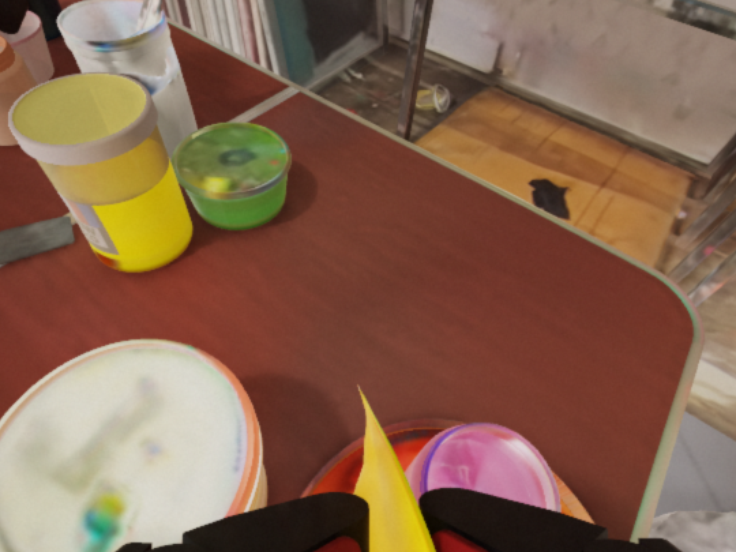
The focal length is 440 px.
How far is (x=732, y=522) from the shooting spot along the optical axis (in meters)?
0.503

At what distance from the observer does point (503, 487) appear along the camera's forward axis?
0.296m

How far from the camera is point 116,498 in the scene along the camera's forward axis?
21.2 cm

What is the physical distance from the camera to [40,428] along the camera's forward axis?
0.750 ft

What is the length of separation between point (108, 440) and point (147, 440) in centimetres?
2.0

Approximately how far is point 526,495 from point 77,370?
0.946ft

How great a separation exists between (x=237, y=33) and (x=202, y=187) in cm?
131.1

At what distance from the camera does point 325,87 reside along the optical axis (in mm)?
1683

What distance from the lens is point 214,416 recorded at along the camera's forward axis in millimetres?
237

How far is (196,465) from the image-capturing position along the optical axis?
0.728 ft

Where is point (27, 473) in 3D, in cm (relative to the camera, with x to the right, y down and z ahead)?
(-16.6, 9.7, 21.6)

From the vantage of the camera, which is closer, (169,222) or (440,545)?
(440,545)

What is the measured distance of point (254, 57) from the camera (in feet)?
4.905

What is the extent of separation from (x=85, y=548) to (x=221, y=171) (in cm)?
34.3

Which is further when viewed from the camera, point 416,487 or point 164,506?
point 416,487

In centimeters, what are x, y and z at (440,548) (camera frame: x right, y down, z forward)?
(2.2, 8.3, 13.3)

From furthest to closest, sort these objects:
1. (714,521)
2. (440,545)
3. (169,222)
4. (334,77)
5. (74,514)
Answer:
(334,77)
(714,521)
(169,222)
(74,514)
(440,545)
